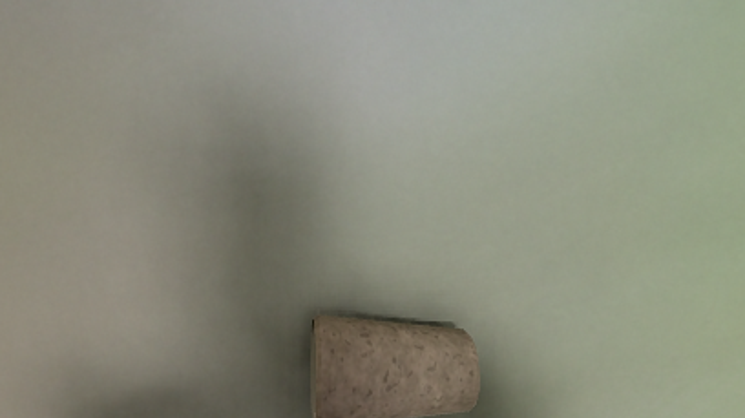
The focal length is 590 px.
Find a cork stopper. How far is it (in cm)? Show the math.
Pixel: (346, 371)
Endpoints: (310, 371), (479, 371)
Size in pixels = 479 − 310 = 169 px
Real size ≈ 3.4 cm
Depth = focal length × real size ÷ size in pixels = 590 × 3.4 ÷ 169 = 11.9 cm
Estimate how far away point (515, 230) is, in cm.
13.0
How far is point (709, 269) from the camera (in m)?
0.130
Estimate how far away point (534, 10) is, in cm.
12.2
